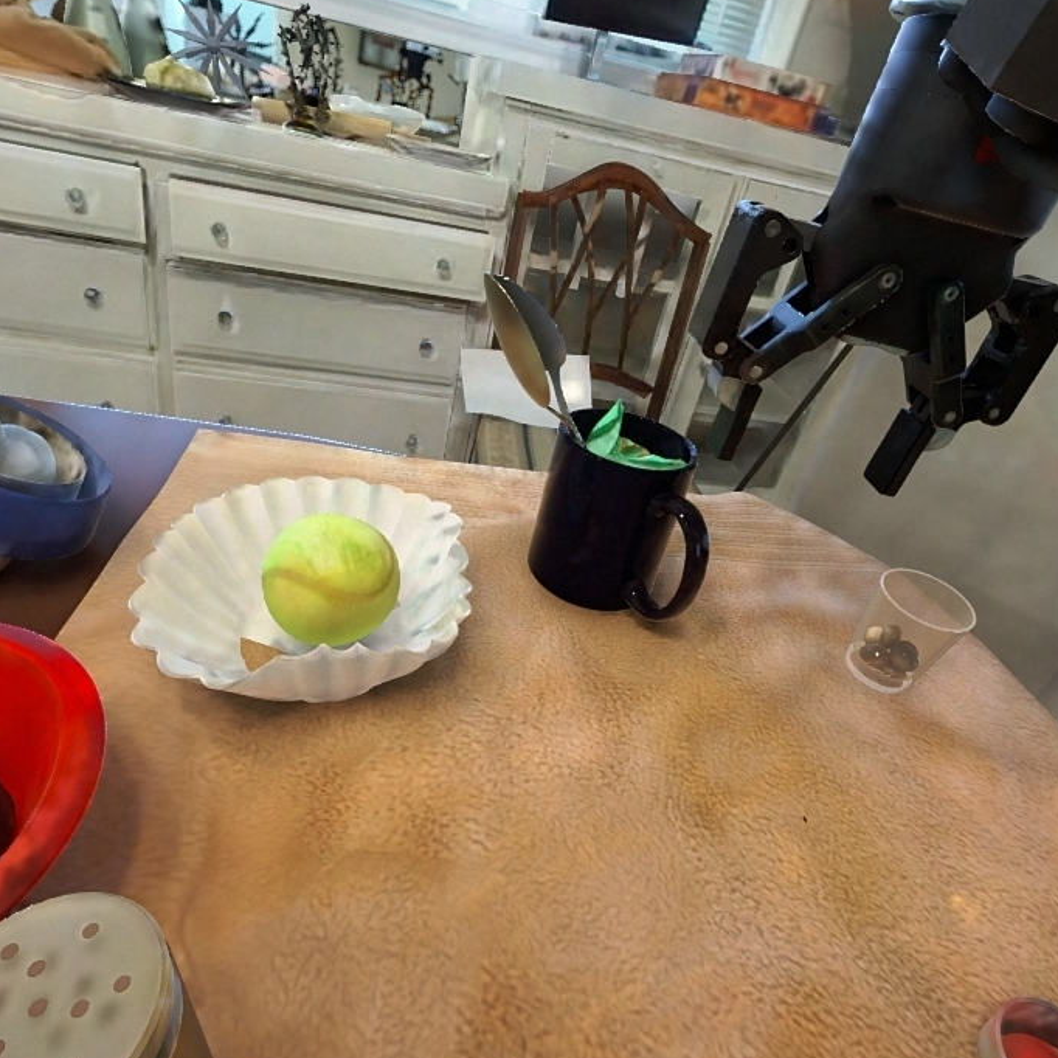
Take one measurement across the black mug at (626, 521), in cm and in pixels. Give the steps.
True size: about 12.1 cm
Edge pixels: (605, 610), (651, 419)
Size in pixels = sqrt((651 - 605)^2 + (610 - 419)^2) = 196 px
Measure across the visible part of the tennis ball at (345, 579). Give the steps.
True size: about 6.1 cm
Edge pixels: (262, 579), (399, 579)
Size in pixels = 399 - 262 = 137 px
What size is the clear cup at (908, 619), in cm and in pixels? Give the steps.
True size: about 7.2 cm
Edge pixels: (854, 674), (945, 583)
Size in pixels = sqrt((945 - 854)^2 + (674 - 583)^2) = 129 px
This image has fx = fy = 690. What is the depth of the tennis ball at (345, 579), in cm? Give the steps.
Distance from the camera = focal length * true size / size in pixels = 690 * 6.1 / 137 = 30.7 cm
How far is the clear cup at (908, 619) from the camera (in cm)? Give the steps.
Distance from the camera = focal length * true size / size in pixels = 690 * 7.2 / 129 = 38.5 cm
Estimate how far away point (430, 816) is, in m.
0.270
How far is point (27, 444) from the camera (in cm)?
34.4
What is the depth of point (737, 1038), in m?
0.225
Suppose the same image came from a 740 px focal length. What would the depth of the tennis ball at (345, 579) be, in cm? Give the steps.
Distance from the camera = focal length * true size / size in pixels = 740 * 6.1 / 137 = 32.9 cm
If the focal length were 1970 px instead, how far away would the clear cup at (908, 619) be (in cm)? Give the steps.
Distance from the camera = focal length * true size / size in pixels = 1970 * 7.2 / 129 = 110.0 cm
